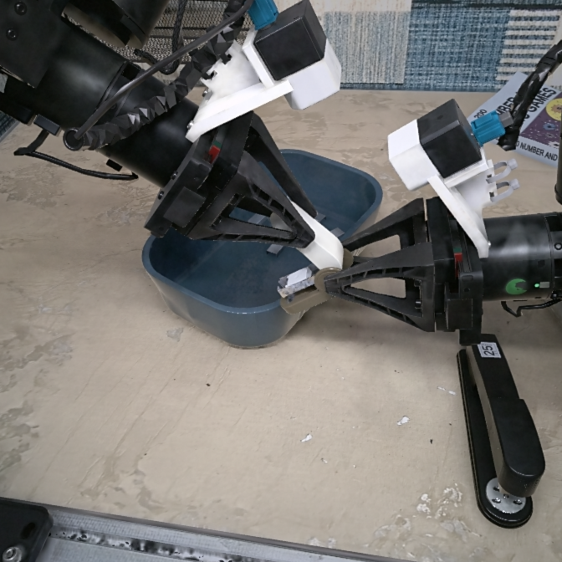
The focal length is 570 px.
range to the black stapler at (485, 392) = 435 millimeters
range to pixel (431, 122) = 332 millimeters
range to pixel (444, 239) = 371 millimeters
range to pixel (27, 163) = 790 millimeters
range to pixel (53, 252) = 645 millimeters
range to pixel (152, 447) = 463 millimeters
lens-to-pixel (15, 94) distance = 318 millimeters
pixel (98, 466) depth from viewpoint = 454 millimeters
